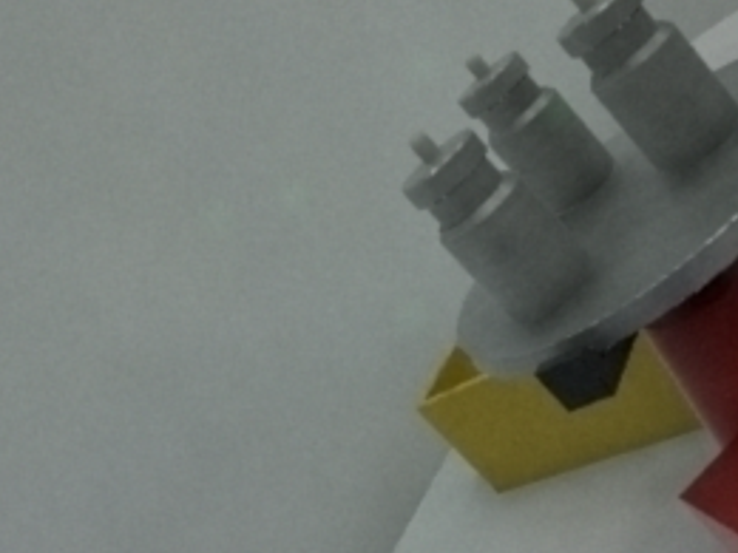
Could you estimate how far the canister at pixel 535,134 is from the camera? Spell it out. Answer: twenty-three centimetres
The point at 696,503 or the point at 520,520, which one's closer? Answer: the point at 696,503
What's the range from the camera to the point at 146,302? Spell it out. Answer: forty-three centimetres
How far back from the lens is the point at 273,32? Spell it out. Answer: fifty-three centimetres
How much distance separates the camera from the point at 688,440? Spell it out. Answer: thirty-four centimetres
Could you check if the point at 535,392 is closer to the camera than 50 centimetres? Answer: yep
